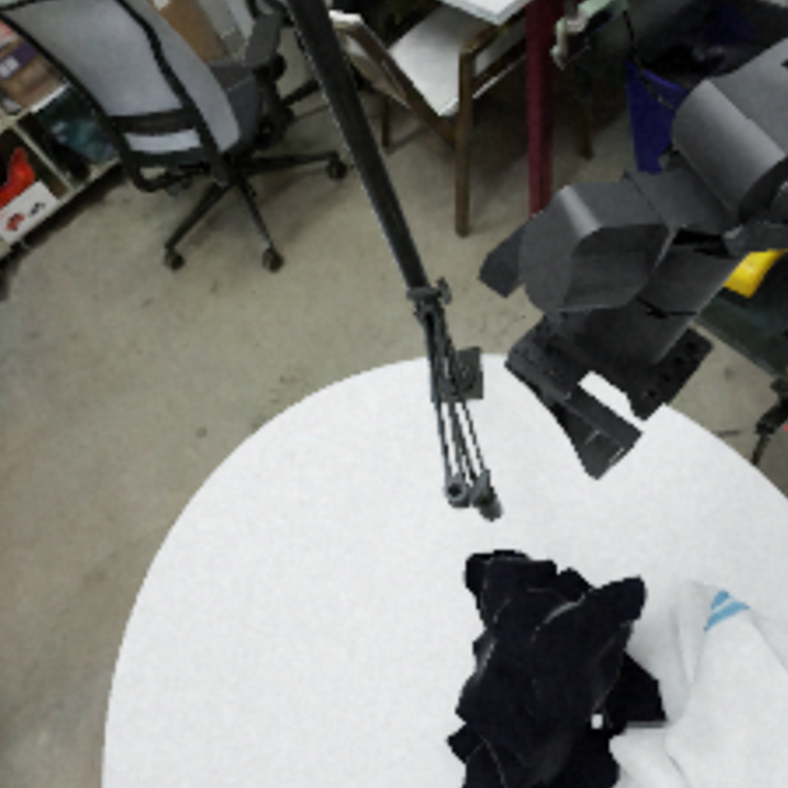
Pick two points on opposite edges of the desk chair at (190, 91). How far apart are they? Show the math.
True size ~ 60.4 cm
Edges: (114, 146), (283, 27)
Size in pixels = sqrt((283 - 114)**2 + (146 - 27)**2) = 207 px
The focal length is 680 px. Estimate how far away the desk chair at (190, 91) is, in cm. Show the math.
Distance = focal length * true size / size in pixels = 680 * 60.4 / 207 = 198.4 cm
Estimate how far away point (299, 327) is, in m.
2.05
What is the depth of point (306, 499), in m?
0.96
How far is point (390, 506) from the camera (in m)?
0.91
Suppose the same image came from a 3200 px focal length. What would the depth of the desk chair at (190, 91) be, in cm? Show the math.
Distance = focal length * true size / size in pixels = 3200 * 60.4 / 207 = 933.7 cm
